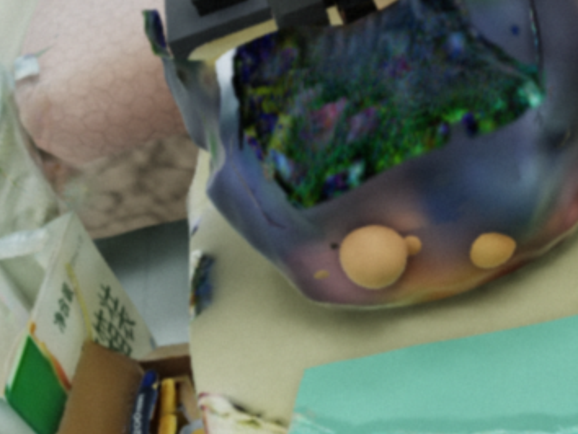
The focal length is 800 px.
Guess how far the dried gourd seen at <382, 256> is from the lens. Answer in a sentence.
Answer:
The range from the camera to the dried gourd seen at <382, 256> is 41.6 cm.
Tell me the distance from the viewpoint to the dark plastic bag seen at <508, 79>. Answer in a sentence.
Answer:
In this image, the depth of the dark plastic bag seen at <508, 79> is roughly 40.4 cm.
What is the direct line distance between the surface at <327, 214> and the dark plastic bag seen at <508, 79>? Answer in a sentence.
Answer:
The 3D distance between the surface at <327, 214> and the dark plastic bag seen at <508, 79> comes to 11.4 cm.
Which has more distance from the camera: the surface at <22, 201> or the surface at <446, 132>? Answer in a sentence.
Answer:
Seen from the camera, of the surface at <446, 132> and the surface at <22, 201> the further one is the surface at <22, 201>.
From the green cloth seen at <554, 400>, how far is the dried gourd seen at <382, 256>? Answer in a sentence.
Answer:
Between the green cloth seen at <554, 400> and the dried gourd seen at <382, 256>, the distance is 11.0 cm.
